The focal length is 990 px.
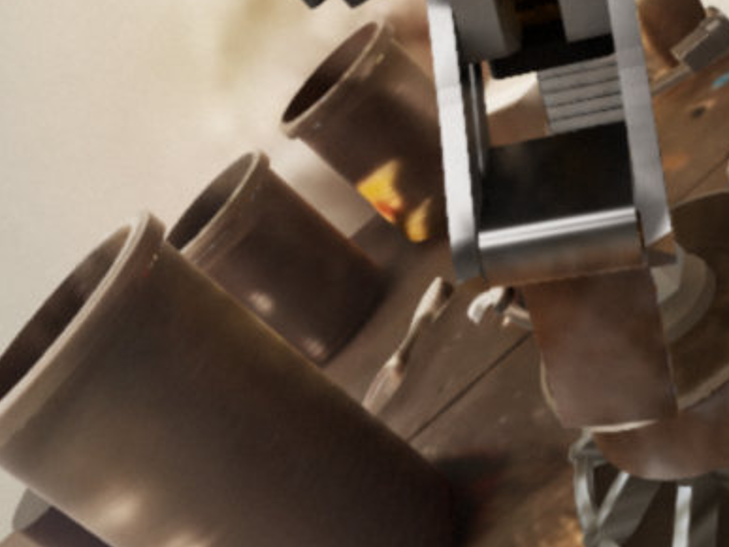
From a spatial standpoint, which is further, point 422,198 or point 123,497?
point 422,198

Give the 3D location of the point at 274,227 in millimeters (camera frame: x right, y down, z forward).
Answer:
(-58, -30, 631)

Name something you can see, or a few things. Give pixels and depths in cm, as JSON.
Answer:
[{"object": "silver open end spanner", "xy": [498, 297], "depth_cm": 50.8}, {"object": "cylinder sleeve", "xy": [255, 506], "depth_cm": 37.6}, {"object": "dark open cylinder", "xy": [375, 127], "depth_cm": 62.0}]

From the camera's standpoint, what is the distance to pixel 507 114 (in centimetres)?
58.4

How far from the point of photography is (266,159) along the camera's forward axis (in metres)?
0.647

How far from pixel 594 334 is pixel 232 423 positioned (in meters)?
0.208

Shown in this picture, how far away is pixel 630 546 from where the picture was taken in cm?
26.2

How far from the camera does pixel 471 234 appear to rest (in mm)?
156

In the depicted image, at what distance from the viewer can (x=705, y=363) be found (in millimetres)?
225

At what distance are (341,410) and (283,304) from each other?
0.234 metres

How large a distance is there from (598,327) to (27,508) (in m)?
0.638

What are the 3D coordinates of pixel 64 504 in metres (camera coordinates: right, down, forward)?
(-0.116, 0.089, 0.377)

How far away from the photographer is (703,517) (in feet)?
0.781

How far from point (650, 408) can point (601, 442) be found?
5.7 cm

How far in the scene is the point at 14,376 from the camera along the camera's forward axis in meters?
0.432

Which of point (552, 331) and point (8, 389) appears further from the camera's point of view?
point (8, 389)

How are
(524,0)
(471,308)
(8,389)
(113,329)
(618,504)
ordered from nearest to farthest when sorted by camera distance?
(524,0) → (618,504) → (113,329) → (8,389) → (471,308)

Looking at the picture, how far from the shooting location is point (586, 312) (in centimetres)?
18.8
